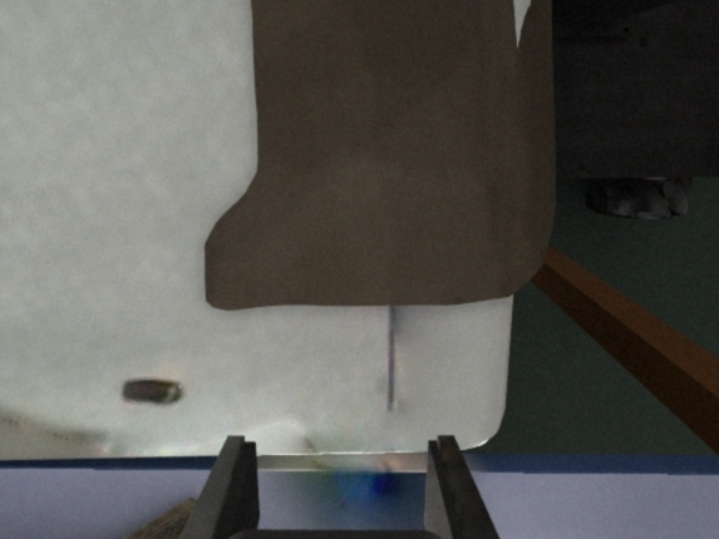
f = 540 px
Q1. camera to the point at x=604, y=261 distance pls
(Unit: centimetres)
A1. 109.4

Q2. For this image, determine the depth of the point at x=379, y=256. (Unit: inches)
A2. 11.2

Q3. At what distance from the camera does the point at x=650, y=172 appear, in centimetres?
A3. 77.4

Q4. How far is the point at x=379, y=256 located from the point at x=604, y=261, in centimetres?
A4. 94.1

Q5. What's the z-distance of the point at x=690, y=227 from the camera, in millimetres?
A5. 1079

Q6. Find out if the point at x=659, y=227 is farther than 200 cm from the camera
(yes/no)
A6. no

